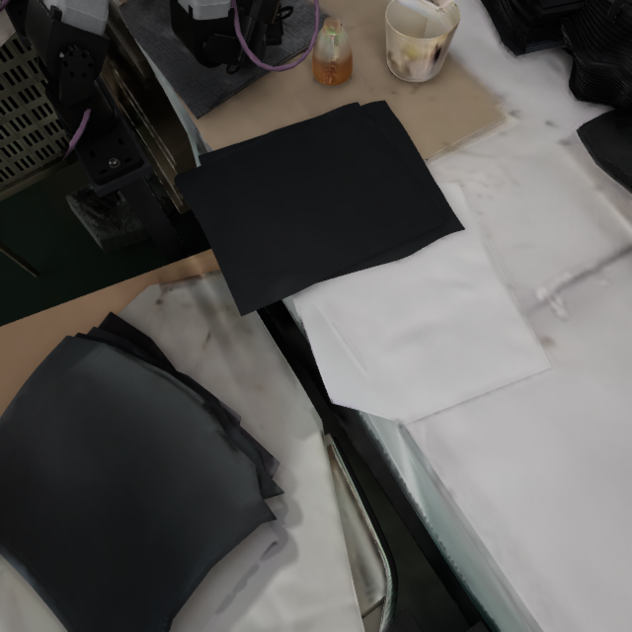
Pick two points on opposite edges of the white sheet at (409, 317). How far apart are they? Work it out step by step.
Real span: about 28.2 cm
Edges: (317, 365), (502, 270)
Span in the image = sqrt((502 - 317)^2 + (365 - 270)^2) = 208 px
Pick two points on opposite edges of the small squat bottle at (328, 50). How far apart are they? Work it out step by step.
Real span: about 6.0 cm
Edges: (313, 50), (351, 50)
Span in the image = 351 - 313 = 38 px
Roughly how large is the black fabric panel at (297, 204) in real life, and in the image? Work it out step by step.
Real span: about 31.3 cm
Edges: (210, 245), (399, 158)
Span in the image = sqrt((399 - 210)^2 + (245 - 158)^2) = 208 px
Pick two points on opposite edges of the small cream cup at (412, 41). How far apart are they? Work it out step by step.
Real span: about 9.9 cm
Edges: (386, 41), (451, 41)
Span in the image = 451 - 386 = 65 px
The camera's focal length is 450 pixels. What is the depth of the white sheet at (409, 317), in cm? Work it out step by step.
Depth = focal length * real span / span in the image = 450 * 28.2 / 208 = 61.0 cm
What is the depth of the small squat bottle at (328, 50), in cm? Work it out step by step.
Depth = focal length * real span / span in the image = 450 * 6.0 / 38 = 71.1 cm
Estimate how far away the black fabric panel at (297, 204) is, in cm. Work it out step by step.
Depth = focal length * real span / span in the image = 450 * 31.3 / 208 = 67.7 cm
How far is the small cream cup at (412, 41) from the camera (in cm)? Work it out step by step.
Depth = focal length * real span / span in the image = 450 * 9.9 / 65 = 68.5 cm
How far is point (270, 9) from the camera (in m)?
0.62
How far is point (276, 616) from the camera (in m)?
0.58
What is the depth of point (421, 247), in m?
0.63
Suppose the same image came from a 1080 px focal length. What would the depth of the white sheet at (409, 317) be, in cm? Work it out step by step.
Depth = focal length * real span / span in the image = 1080 * 28.2 / 208 = 146.4 cm
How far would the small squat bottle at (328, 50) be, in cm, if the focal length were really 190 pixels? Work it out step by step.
Depth = focal length * real span / span in the image = 190 * 6.0 / 38 = 30.0 cm
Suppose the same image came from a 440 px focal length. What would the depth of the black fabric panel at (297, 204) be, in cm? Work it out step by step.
Depth = focal length * real span / span in the image = 440 * 31.3 / 208 = 66.2 cm
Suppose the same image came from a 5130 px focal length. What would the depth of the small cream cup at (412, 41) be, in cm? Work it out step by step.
Depth = focal length * real span / span in the image = 5130 * 9.9 / 65 = 781.3 cm
